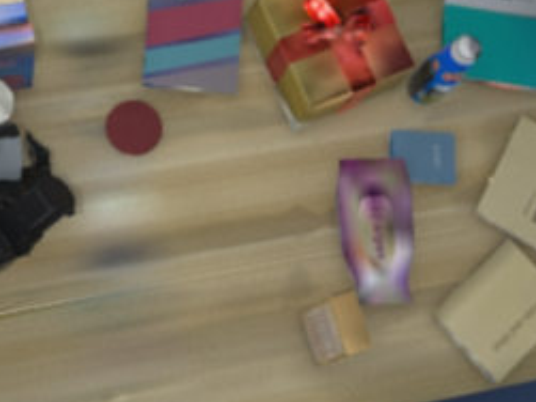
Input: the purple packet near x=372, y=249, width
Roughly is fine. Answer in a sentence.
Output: To grasp the purple packet near x=372, y=249, the gripper must open about 0.1 meters.
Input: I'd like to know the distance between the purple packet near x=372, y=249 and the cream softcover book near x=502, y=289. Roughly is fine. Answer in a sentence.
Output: The Euclidean distance from the purple packet near x=372, y=249 to the cream softcover book near x=502, y=289 measures 0.2 meters.
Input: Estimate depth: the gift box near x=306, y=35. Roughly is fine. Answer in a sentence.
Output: From the lens, the gift box near x=306, y=35 is about 1.9 meters away.
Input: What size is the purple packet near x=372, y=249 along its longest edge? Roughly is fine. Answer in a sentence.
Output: The physical length of the purple packet near x=372, y=249 comes to roughly 0.2 meters.
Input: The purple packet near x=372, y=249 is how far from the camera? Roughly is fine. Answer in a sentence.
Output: From where the picture was taken, the purple packet near x=372, y=249 is about 1.9 meters away.
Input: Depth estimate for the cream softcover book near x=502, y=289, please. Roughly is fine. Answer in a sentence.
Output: The image puts the cream softcover book near x=502, y=289 at a depth of 2.0 meters.
